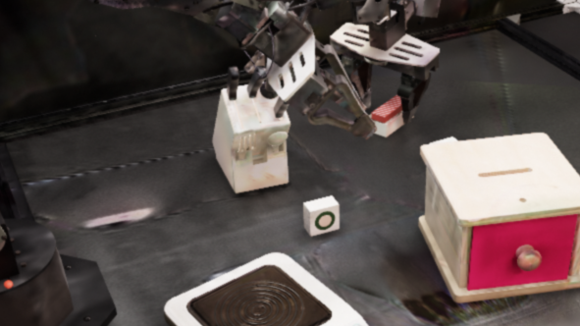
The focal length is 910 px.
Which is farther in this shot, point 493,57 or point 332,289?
point 493,57

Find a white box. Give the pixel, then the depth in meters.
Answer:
(328, 213), 1.062 meters

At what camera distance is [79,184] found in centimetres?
118.4

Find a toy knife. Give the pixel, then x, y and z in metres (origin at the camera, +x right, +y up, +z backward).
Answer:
(232, 92), at (-0.069, 0.084, -1.086)

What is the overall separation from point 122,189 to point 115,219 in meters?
0.067

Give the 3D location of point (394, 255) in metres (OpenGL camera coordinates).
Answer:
(0.118, -0.105, -1.036)

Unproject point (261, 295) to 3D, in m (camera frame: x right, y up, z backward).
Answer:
(-0.029, -0.135, -0.933)

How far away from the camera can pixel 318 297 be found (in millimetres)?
927

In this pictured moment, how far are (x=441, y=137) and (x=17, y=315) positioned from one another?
640 mm

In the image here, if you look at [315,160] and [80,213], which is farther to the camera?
[315,160]

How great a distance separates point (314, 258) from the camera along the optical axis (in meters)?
1.036

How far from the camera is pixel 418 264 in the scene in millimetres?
1021

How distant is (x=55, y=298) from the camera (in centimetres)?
88.2

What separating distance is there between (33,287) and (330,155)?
1.613 feet

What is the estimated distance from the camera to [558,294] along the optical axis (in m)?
0.971

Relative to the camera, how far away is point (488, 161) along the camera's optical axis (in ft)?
3.262

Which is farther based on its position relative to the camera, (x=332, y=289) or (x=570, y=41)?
(x=570, y=41)

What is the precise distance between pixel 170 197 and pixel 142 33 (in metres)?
0.290

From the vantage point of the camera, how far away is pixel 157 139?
1275 mm
